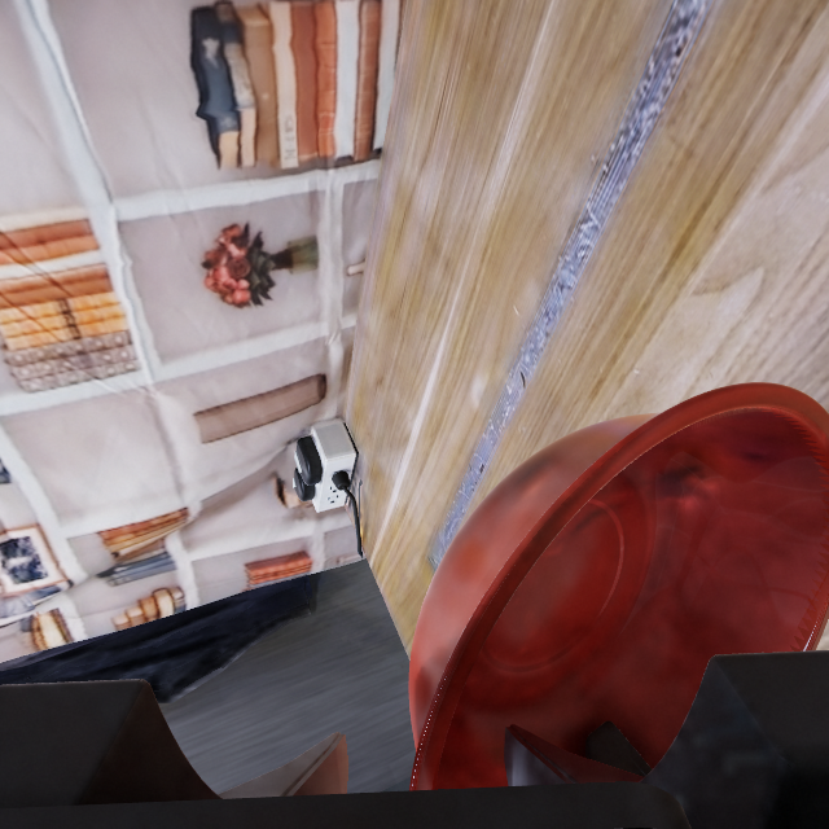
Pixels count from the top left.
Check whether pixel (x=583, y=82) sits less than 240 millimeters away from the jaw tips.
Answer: No
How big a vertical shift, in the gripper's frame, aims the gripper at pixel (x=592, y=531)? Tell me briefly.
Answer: 13 millimeters up.
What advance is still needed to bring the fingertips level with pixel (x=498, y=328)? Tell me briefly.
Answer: Estimated 354 millimeters.
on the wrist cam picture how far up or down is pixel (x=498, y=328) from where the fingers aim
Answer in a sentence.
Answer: That's 1 millimeter up, gripper frame.
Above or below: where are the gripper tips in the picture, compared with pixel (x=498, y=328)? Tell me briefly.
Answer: The gripper tips appear below pixel (x=498, y=328) in the picture.
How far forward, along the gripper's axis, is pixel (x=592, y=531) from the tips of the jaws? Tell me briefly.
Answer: About 69 millimeters, forward only.
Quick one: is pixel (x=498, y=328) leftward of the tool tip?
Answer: No
